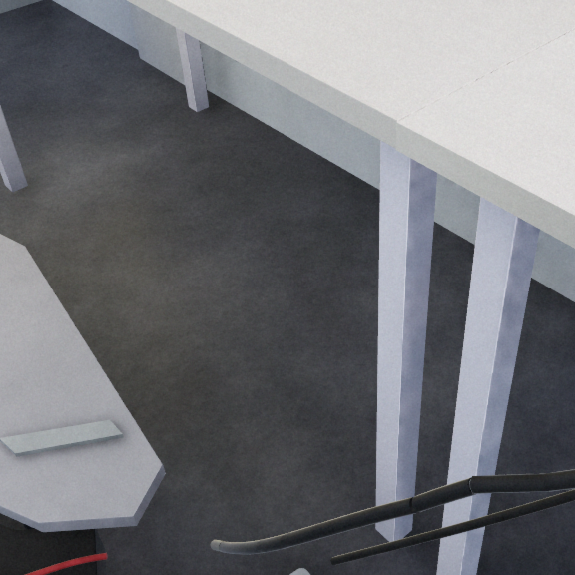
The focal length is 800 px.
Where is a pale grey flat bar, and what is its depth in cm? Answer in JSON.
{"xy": [103, 429], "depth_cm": 81.6}
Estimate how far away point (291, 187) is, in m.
1.848
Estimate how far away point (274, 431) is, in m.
1.327
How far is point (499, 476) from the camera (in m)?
0.359
